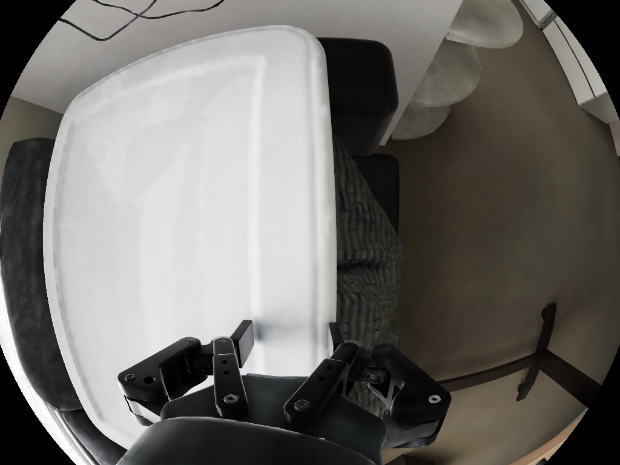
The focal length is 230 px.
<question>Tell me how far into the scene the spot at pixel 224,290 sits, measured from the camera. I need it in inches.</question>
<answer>Close to 7 inches.</answer>
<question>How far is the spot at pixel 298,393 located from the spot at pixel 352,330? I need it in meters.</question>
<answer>About 0.17 meters apart.</answer>
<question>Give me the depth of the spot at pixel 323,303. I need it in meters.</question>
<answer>Roughly 0.15 meters.</answer>
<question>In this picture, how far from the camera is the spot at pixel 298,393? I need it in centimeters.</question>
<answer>It's roughly 7 centimeters from the lens.</answer>
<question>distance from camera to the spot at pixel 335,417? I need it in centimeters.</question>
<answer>Around 6 centimeters.</answer>
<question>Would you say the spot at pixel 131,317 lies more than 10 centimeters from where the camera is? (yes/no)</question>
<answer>Yes</answer>
